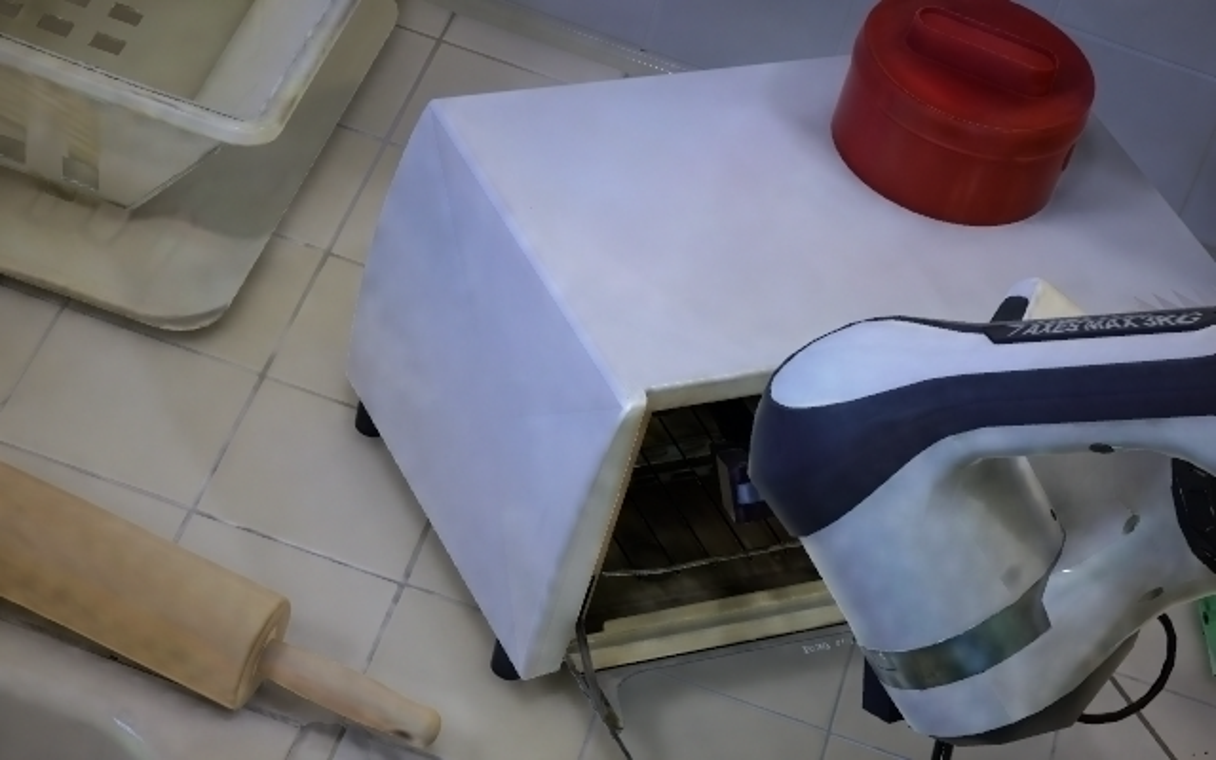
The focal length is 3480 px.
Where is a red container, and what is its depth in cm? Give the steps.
Position in the image: (949, 130)
Edge pixels: (847, 72), (1077, 141)
Size in pixels = sqrt((1077 - 847)^2 + (141 - 72)^2) = 240 px
Real size ≈ 11.7 cm
Depth = focal length * real size / size in pixels = 3480 * 11.7 / 240 = 169.7 cm
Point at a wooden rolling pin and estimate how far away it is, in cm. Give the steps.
Position in the image: (147, 605)
Edge pixels: (178, 683), (232, 570)
Size in pixels = sqrt((232 - 178)^2 + (683 - 570)^2) = 125 px
Real size ≈ 5.8 cm
Depth = focal length * real size / size in pixels = 3480 * 5.8 / 125 = 161.5 cm
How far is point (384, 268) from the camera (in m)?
1.732
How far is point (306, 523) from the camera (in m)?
1.744
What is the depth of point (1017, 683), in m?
1.375
